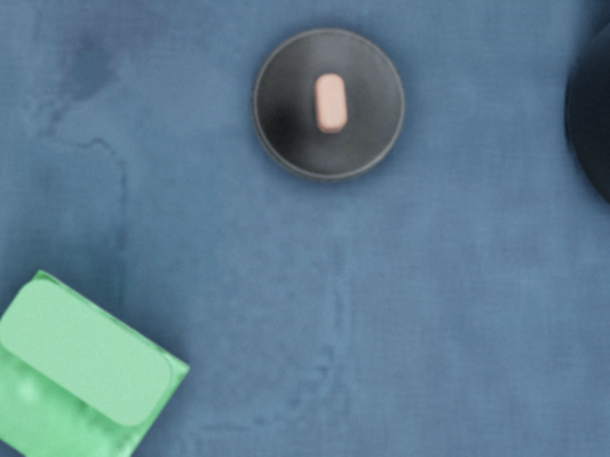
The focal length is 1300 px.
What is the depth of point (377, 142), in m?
0.48
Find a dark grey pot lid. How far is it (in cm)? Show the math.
Pixel: (348, 127)
Edge pixels: (328, 27), (328, 183)
Span in pixels = 183 − 27 = 156 px
Physical span ≈ 5.9 cm
Depth = focal length × physical span / span in pixels = 1300 × 5.9 / 156 = 49.2 cm
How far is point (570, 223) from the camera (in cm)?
49.1
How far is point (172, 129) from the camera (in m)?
0.49
